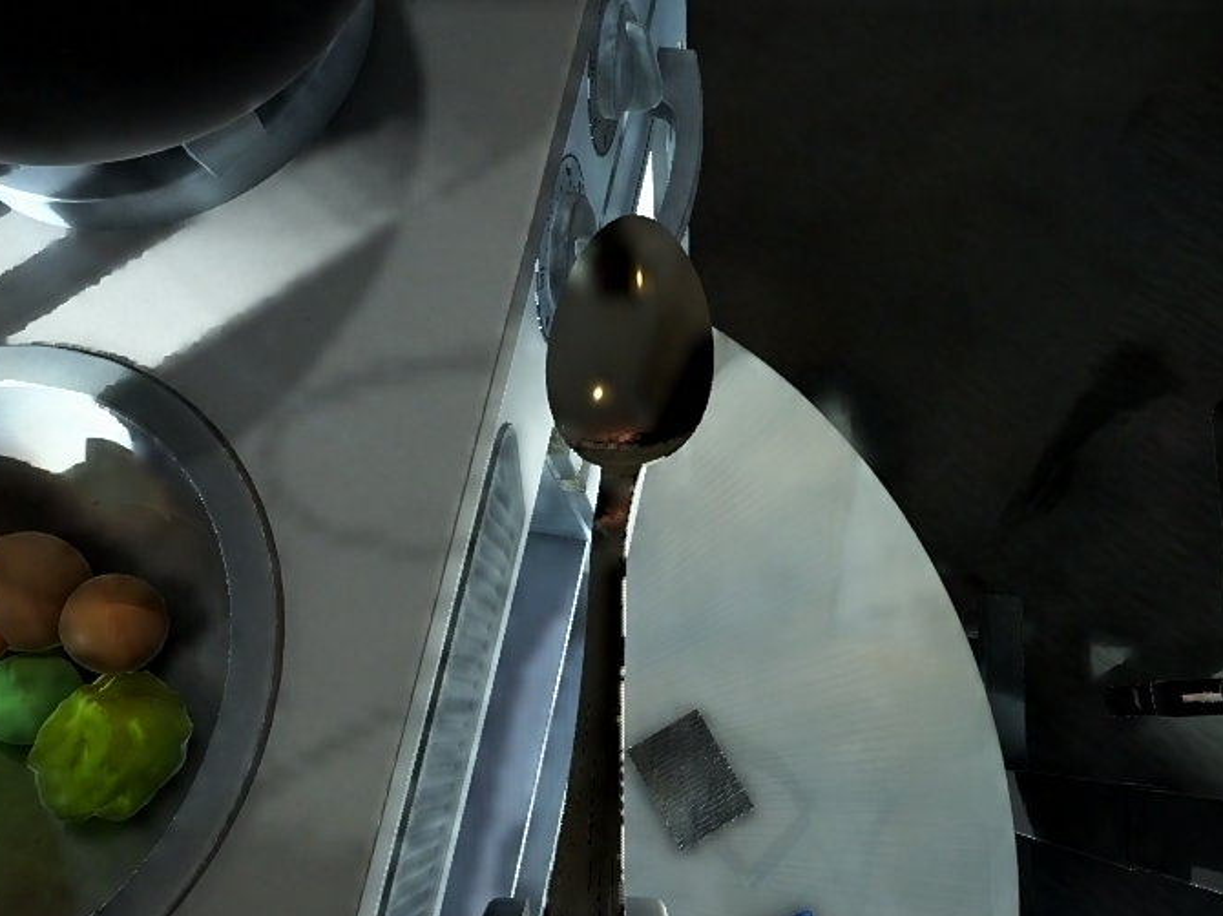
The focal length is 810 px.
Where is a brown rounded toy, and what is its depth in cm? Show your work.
Location: (4, 575)
Endpoints: (53, 647), (67, 542)
Size in pixels = sqrt((67 - 53)^2 + (647 - 542)^2) = 106 px
True size: about 3.1 cm
Distance = focal length * true size / size in pixels = 810 * 3.1 / 106 = 23.7 cm
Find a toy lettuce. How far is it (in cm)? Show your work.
Location: (117, 750)
Endpoints: (62, 700), (154, 793)
Size in pixels = sqrt((154 - 62)^2 + (793 - 700)^2) = 131 px
True size: about 3.7 cm
Distance = focal length * true size / size in pixels = 810 * 3.7 / 131 = 22.9 cm
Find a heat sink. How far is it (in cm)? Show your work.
Location: (692, 776)
Endpoints: (660, 730), (717, 828)
Size in pixels = sqrt((717 - 660)^2 + (828 - 730)^2) = 113 px
True size: about 7.9 cm
Distance = focal length * true size / size in pixels = 810 * 7.9 / 113 = 56.6 cm
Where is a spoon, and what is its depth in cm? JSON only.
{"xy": [645, 320], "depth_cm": 15.6}
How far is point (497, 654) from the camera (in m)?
0.27
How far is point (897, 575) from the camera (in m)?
0.62
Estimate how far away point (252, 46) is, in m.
0.15
